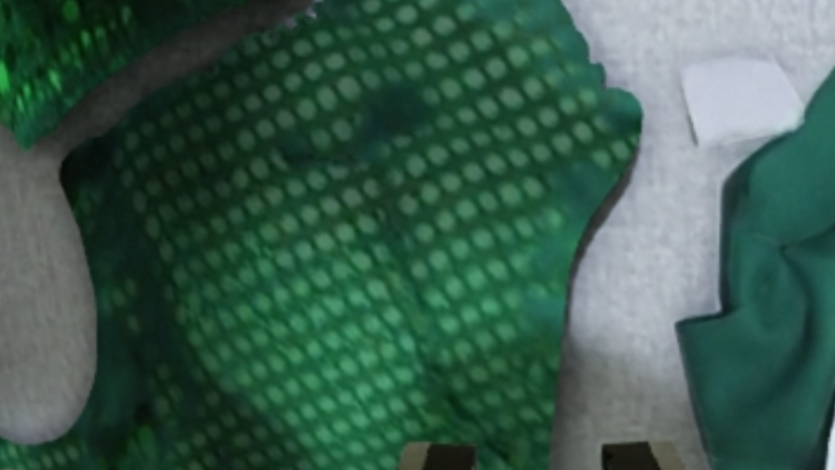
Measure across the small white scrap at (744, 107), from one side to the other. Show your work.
Actual size ≈ 2.7 cm
Edges: (734, 57), (750, 138)
Apparent size = √((750 − 734)² + (138 − 57)²) = 83 px
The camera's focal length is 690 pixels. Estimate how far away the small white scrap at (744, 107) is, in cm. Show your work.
Depth = focal length × actual size ÷ apparent size = 690 × 2.7 ÷ 83 = 22.4 cm
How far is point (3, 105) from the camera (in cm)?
18.0
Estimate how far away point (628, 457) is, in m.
0.124
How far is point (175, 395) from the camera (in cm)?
20.8
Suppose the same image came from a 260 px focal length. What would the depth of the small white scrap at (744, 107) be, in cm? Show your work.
Depth = focal length × actual size ÷ apparent size = 260 × 2.7 ÷ 83 = 8.5 cm
